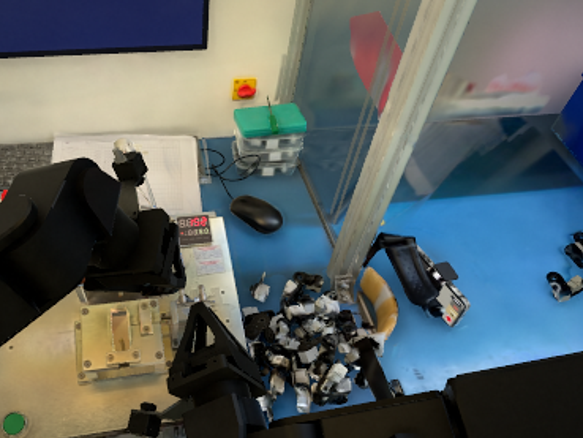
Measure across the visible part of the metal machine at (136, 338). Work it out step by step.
True size: about 13.2 cm
Edges: (75, 345), (178, 334)
Apparent size = sqrt((178 - 75)^2 + (345 - 334)^2) = 104 px
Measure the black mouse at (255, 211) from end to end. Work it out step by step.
True size: about 10.5 cm
Edges: (237, 197), (279, 229)
Apparent size = sqrt((279 - 237)^2 + (229 - 197)^2) = 53 px
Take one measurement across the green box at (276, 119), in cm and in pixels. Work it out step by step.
True size: about 14.0 cm
Edges: (235, 124), (303, 116)
Apparent size = sqrt((303 - 235)^2 + (124 - 116)^2) = 68 px
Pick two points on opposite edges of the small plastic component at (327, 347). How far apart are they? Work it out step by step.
True size: about 4.7 cm
Edges: (324, 363), (331, 334)
Apparent size = sqrt((331 - 324)^2 + (363 - 334)^2) = 30 px
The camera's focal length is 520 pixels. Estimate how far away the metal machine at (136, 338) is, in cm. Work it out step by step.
Distance = focal length * true size / apparent size = 520 * 13.2 / 104 = 66.0 cm
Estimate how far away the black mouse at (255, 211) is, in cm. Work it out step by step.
Distance = focal length * true size / apparent size = 520 * 10.5 / 53 = 103.0 cm
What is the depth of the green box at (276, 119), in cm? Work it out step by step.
Distance = focal length * true size / apparent size = 520 * 14.0 / 68 = 107.1 cm
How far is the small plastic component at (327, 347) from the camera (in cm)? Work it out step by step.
Distance = focal length * true size / apparent size = 520 * 4.7 / 30 = 81.5 cm
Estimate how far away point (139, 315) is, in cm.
63.6
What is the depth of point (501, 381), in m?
0.372
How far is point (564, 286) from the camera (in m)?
0.915
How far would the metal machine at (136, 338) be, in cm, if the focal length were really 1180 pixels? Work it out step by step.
Distance = focal length * true size / apparent size = 1180 * 13.2 / 104 = 149.8 cm
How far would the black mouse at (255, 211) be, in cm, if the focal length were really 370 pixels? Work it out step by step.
Distance = focal length * true size / apparent size = 370 * 10.5 / 53 = 73.3 cm
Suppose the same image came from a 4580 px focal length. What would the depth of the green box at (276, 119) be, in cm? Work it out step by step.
Distance = focal length * true size / apparent size = 4580 * 14.0 / 68 = 942.9 cm
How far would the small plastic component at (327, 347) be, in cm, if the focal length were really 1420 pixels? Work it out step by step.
Distance = focal length * true size / apparent size = 1420 * 4.7 / 30 = 222.5 cm
